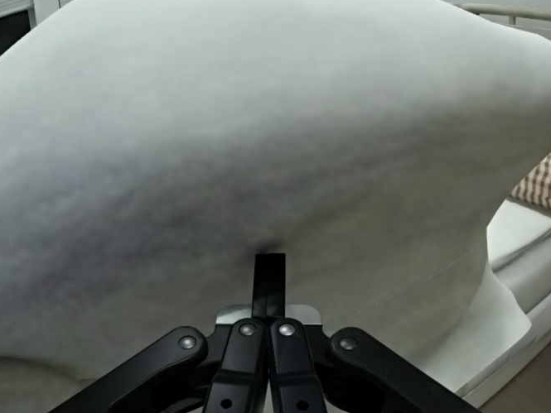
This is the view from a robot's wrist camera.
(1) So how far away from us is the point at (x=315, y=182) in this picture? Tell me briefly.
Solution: The point at (x=315, y=182) sits 11.2 centimetres from the camera.
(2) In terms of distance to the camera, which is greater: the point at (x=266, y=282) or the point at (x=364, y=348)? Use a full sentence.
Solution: Between the point at (x=266, y=282) and the point at (x=364, y=348), the object deeper in the scene is the point at (x=266, y=282).
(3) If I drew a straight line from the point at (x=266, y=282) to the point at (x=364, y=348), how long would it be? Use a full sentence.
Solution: Going straight from the point at (x=266, y=282) to the point at (x=364, y=348) covers 4.5 centimetres.
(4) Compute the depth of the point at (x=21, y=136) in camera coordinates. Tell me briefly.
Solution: The point at (x=21, y=136) is at a depth of 8.3 centimetres.
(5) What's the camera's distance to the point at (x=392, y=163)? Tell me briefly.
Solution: The depth of the point at (x=392, y=163) is 12.3 centimetres.
